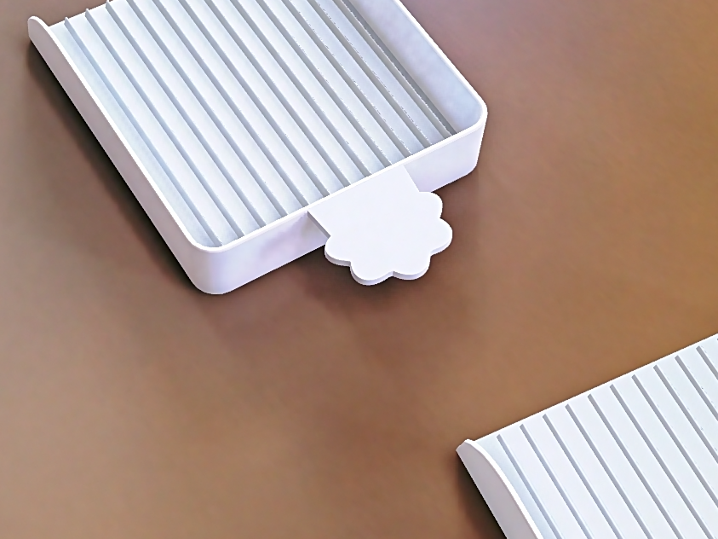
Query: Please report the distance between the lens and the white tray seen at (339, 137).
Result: 24.5 cm
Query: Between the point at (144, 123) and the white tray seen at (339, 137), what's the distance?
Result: 3.1 cm
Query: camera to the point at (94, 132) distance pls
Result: 24.4 cm
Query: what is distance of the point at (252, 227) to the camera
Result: 23.6 cm
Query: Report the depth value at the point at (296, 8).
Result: 25.9 cm
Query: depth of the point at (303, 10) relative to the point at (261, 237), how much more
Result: 3.7 cm
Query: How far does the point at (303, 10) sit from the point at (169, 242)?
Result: 5.2 cm
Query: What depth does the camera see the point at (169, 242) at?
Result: 23.2 cm
